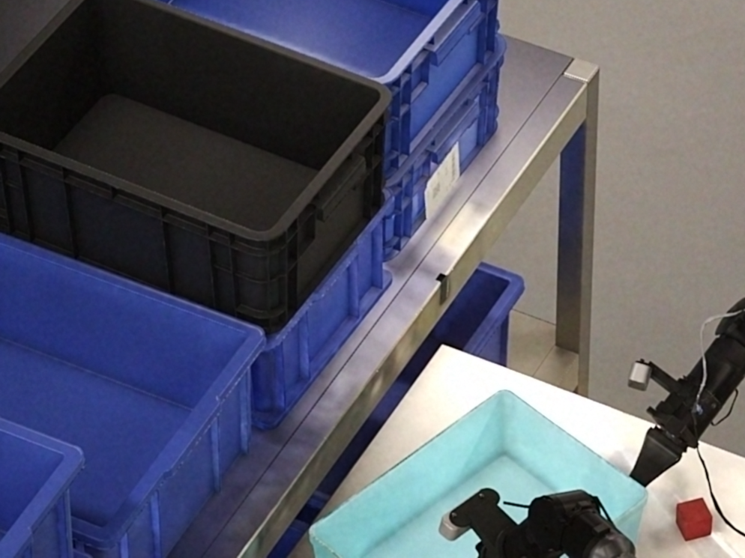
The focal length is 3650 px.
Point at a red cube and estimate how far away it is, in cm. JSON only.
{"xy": [688, 522], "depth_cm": 430.0}
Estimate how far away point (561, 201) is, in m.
4.927
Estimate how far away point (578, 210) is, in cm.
492.2
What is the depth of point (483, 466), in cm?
440.1
